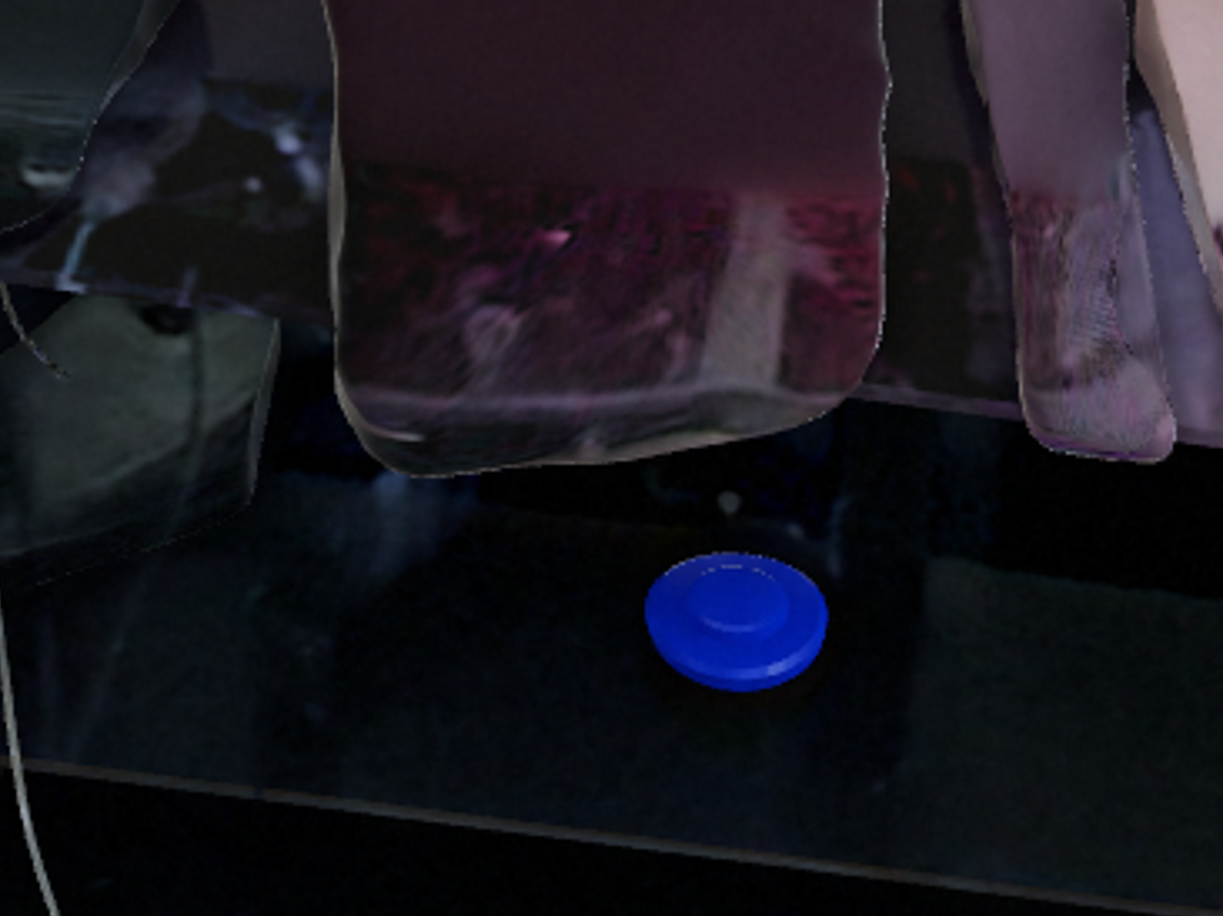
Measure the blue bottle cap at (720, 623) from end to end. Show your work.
Actual size ≈ 5.4 cm
Endpoints: (649, 623), (824, 623)
Size in pixels = 824 - 649 = 175 px
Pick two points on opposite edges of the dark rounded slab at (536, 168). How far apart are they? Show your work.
Actual size ≈ 13.8 cm
Endpoints: (331, 175), (885, 157)
Size in pixels = √((885 - 331)² + (175 - 157)²) = 554 px
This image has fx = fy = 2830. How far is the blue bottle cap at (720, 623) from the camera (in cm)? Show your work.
Depth = focal length · actual size / size in pixels = 2830 · 5.4 / 175 = 87.3 cm
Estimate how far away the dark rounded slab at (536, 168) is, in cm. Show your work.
Depth = focal length · actual size / size in pixels = 2830 · 13.8 / 554 = 70.5 cm
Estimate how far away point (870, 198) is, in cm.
71.3
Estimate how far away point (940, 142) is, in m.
0.761
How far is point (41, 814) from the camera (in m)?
1.051
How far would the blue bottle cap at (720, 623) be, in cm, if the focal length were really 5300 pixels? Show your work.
Depth = focal length · actual size / size in pixels = 5300 · 5.4 / 175 = 163.5 cm
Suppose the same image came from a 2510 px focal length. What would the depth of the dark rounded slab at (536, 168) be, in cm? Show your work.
Depth = focal length · actual size / size in pixels = 2510 · 13.8 / 554 = 62.5 cm
